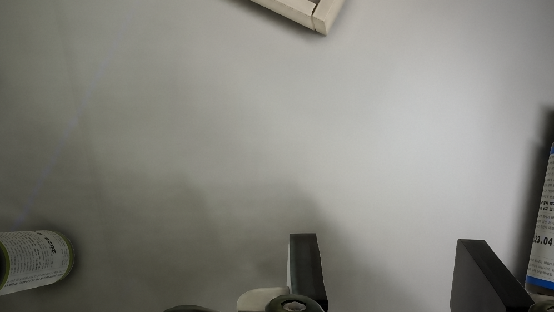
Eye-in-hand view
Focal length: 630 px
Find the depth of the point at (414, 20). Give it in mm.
278 millimetres
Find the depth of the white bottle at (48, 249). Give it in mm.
259 millimetres
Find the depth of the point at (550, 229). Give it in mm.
244 millimetres
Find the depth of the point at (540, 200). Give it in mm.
265 millimetres
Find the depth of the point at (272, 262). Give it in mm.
275 millimetres
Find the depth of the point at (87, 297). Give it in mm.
282 millimetres
